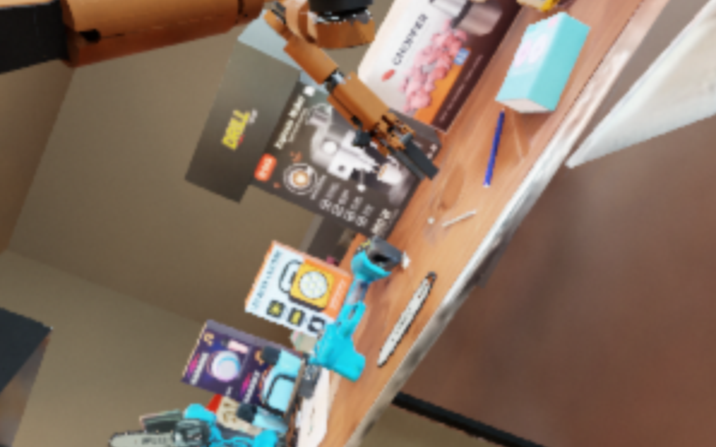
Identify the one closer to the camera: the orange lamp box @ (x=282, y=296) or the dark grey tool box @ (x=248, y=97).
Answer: The dark grey tool box.
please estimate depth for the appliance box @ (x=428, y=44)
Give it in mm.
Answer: About 891 mm.
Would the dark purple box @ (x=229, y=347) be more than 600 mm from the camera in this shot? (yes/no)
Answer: Yes.
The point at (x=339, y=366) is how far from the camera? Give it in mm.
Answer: About 939 mm.
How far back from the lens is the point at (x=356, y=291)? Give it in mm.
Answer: About 990 mm.
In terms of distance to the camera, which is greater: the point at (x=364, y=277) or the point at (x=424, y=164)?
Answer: The point at (x=364, y=277).
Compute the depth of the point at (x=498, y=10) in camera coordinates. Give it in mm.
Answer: About 851 mm.
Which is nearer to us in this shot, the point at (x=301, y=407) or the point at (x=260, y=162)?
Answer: The point at (x=260, y=162).
